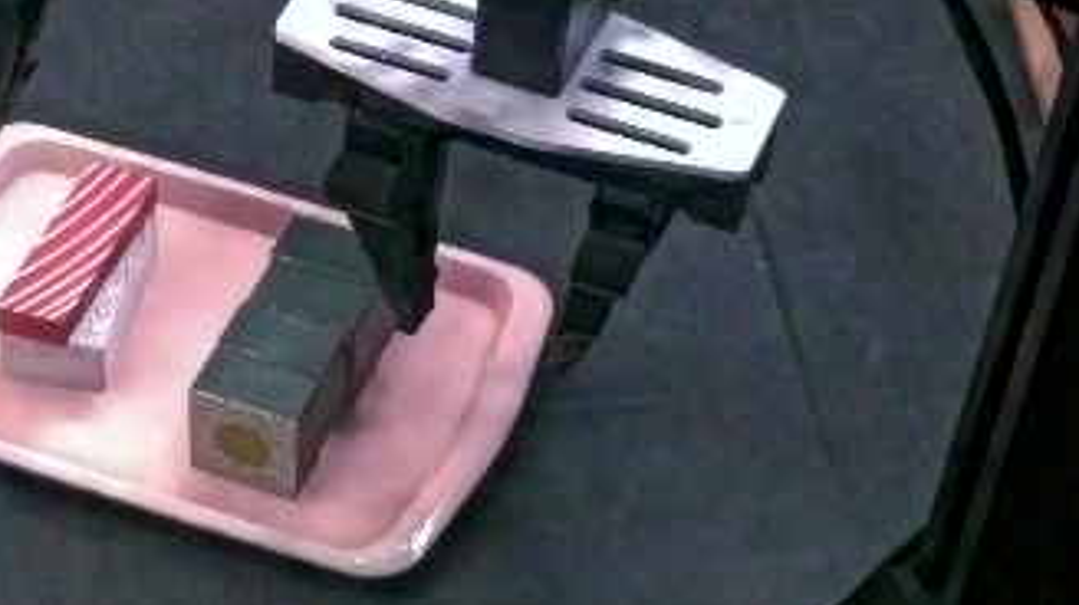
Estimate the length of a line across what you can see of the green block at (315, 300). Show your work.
Real span: about 4.9 cm
Opposite edges: (282, 263), (377, 367)
Span in the image = sqrt((377 - 282)^2 + (367 - 263)^2) = 141 px
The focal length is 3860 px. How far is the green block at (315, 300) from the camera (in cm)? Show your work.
Depth = focal length * real span / span in the image = 3860 * 4.9 / 141 = 134.1 cm
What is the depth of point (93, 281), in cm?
128.1
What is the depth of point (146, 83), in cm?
140.4
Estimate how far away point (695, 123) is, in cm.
116.3
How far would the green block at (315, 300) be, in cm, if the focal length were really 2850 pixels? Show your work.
Depth = focal length * real span / span in the image = 2850 * 4.9 / 141 = 99.0 cm
